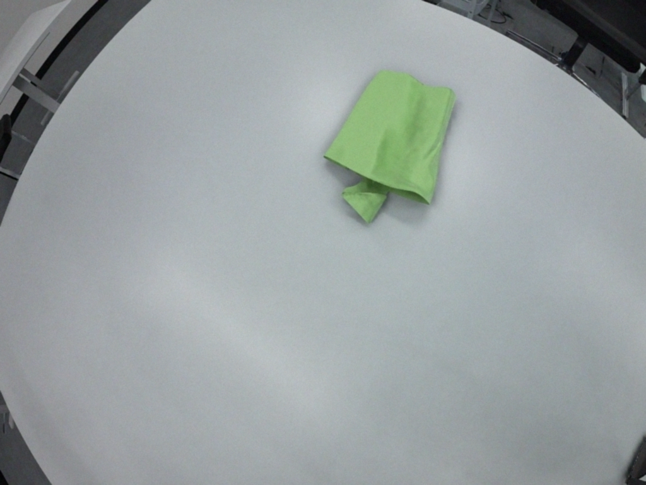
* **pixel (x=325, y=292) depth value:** 0.188 meters
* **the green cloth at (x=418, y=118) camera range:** 0.190 meters
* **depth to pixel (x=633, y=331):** 0.137 meters
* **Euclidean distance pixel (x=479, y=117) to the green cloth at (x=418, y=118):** 0.056 meters
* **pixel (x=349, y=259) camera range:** 0.190 meters
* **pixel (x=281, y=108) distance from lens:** 0.223 meters
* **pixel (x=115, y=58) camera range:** 0.302 meters
